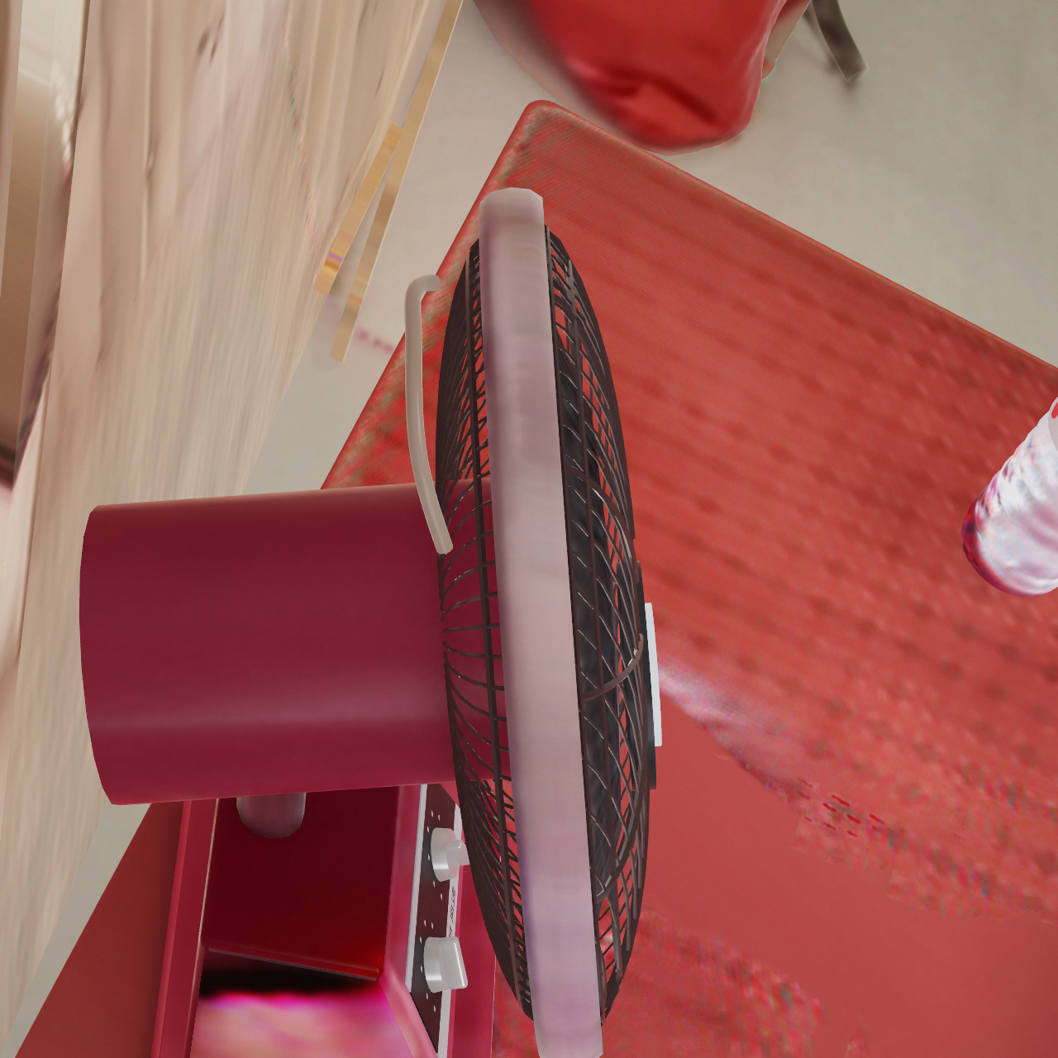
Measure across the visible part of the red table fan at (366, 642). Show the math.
Real size ≈ 18.7 cm
Opposite edges: (81, 672), (652, 612)
Size in the image = √((652 − 81)² + (672 − 612)²) = 574 px
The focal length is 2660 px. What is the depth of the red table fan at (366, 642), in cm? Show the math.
Depth = focal length × real size ÷ size in the image = 2660 × 18.7 ÷ 574 = 86.7 cm
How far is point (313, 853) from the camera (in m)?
1.011
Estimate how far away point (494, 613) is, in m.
0.865
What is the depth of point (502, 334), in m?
0.799
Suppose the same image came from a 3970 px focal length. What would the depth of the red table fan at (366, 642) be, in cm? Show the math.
Depth = focal length × real size ÷ size in the image = 3970 × 18.7 ÷ 574 = 129.3 cm
